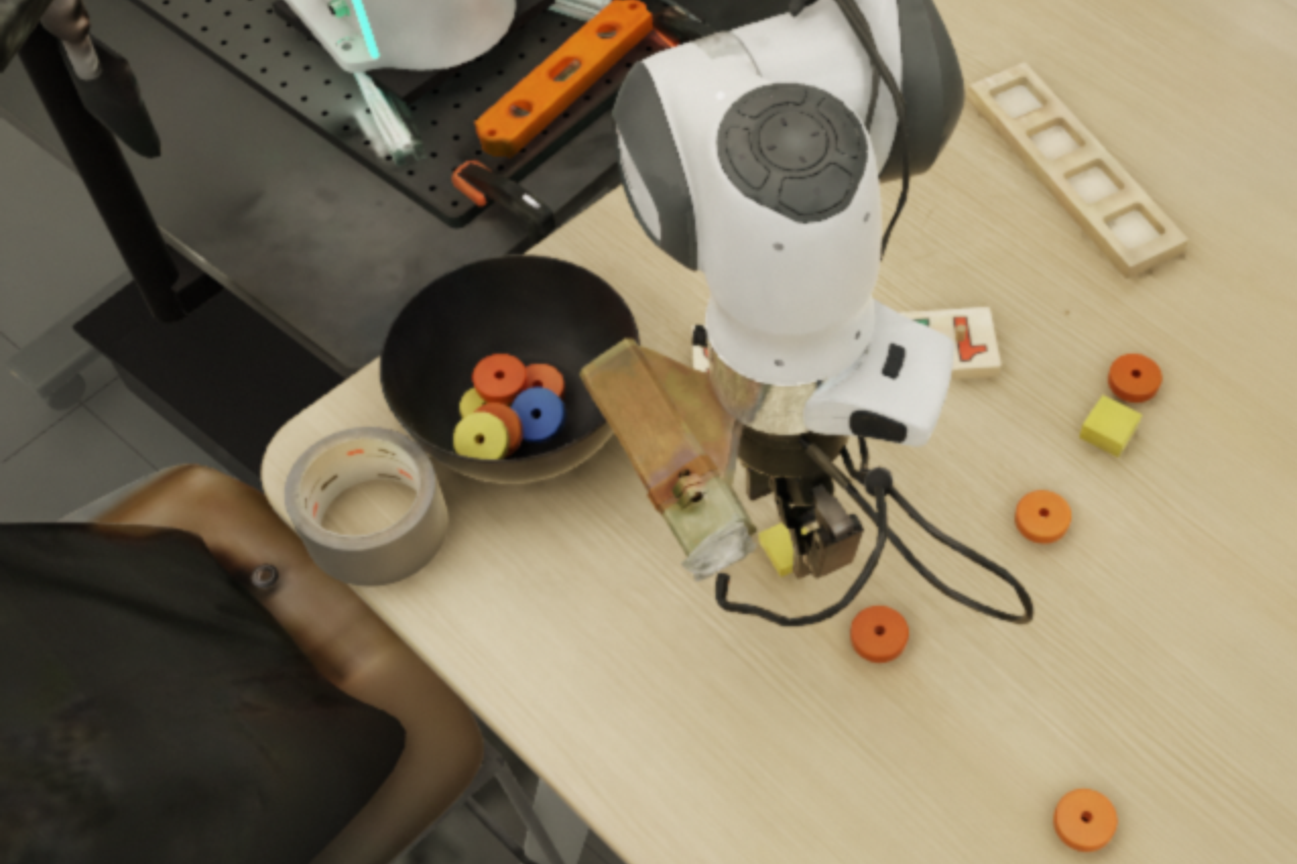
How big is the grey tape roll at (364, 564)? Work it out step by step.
True size ≈ 10.6 cm
Edge pixels: (331, 433), (404, 579)
Size in the image = √((404 - 331)² + (579 - 433)²) = 163 px
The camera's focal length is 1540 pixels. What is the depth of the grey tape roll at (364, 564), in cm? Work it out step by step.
Depth = focal length · true size / size in the image = 1540 · 10.6 / 163 = 100.1 cm
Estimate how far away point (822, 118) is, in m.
0.70
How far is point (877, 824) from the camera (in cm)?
91.8
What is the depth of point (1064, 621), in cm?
98.9
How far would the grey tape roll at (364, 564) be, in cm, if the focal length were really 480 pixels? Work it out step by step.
Depth = focal length · true size / size in the image = 480 · 10.6 / 163 = 31.2 cm
